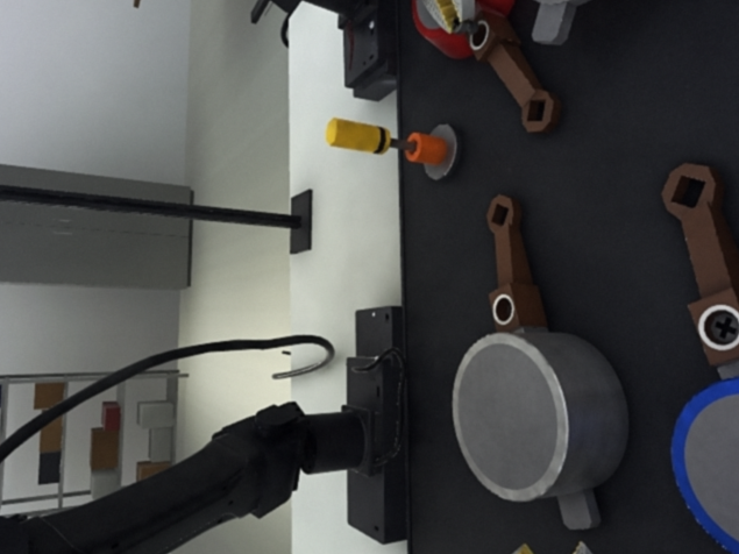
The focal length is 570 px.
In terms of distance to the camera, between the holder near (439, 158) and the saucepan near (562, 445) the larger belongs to the holder.
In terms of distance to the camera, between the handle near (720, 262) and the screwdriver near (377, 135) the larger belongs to the screwdriver.
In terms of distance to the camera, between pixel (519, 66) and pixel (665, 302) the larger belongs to pixel (519, 66).
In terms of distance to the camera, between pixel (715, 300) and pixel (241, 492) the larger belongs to pixel (241, 492).
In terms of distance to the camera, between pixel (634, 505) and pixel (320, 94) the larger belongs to pixel (320, 94).
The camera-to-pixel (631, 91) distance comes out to 40.1 cm.
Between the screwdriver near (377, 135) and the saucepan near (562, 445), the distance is 31.6 cm.
